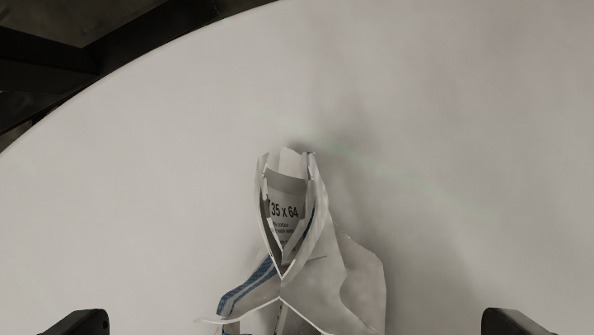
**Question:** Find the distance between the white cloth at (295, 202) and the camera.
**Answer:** Around 24.3 cm

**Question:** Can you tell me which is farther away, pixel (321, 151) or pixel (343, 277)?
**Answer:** Pixel (321, 151)

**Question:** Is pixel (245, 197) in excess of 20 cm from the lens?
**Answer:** Yes

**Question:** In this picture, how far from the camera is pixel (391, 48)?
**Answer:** Around 29.6 cm

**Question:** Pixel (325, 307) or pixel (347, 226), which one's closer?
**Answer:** Pixel (325, 307)

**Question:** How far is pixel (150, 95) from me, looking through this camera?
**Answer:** Around 30.1 cm

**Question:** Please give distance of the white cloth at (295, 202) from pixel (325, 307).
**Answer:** Around 5.3 cm

